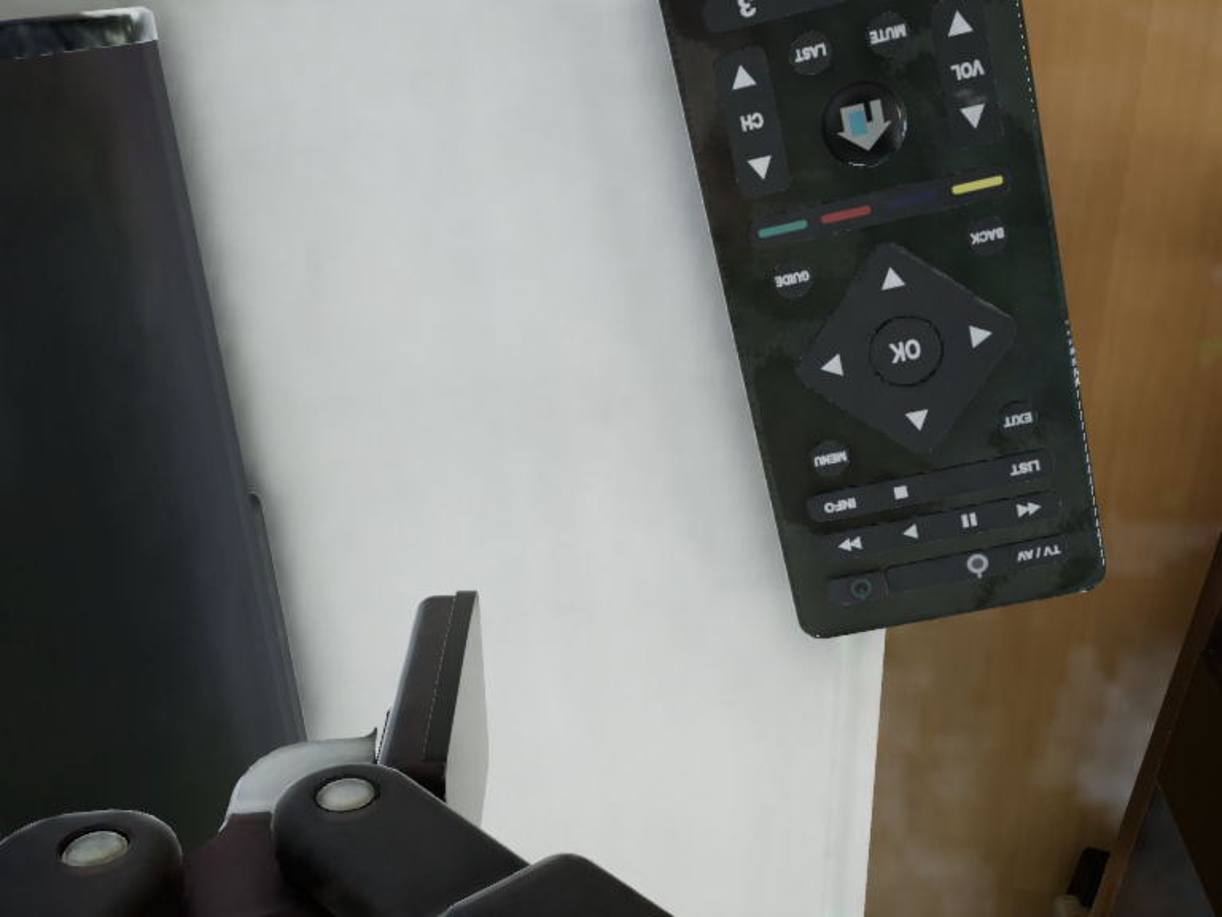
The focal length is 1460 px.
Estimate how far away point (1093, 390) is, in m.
0.915
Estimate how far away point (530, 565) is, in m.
0.291
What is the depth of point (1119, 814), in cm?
100.8
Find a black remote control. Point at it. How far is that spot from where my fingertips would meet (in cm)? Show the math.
Where the fingertips would meet: at (850, 616), depth ≈ 17.4 cm
Black remote control: at (912, 468), depth ≈ 25.1 cm
Ahead = object depth - fingertip depth = 25.1 - 17.4 = 7.7 cm
Right of the fingertips ≈ 2.3 cm
Down from the fingertips ≈ -1.7 cm
Straight-line distance = √(ahead² + right² + down²) = √(7.7² + 2.3² + (-1.7)²) = 8.2 cm
